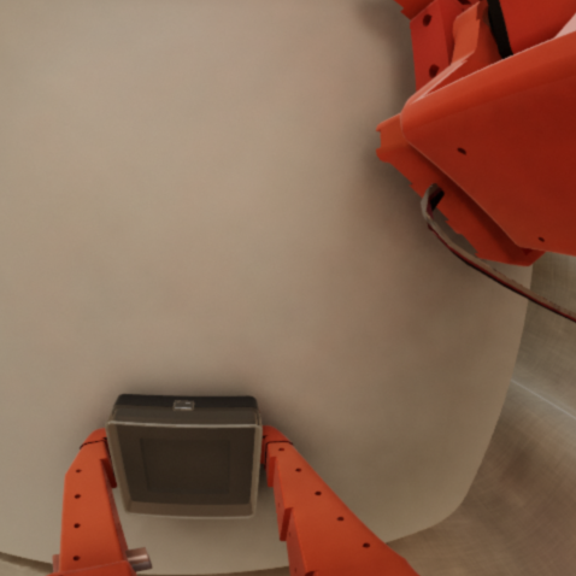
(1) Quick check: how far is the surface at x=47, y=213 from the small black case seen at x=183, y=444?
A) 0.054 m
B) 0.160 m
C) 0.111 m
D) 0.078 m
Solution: D
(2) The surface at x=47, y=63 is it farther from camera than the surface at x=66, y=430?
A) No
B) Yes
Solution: A
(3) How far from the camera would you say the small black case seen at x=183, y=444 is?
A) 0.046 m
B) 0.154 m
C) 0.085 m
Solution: C
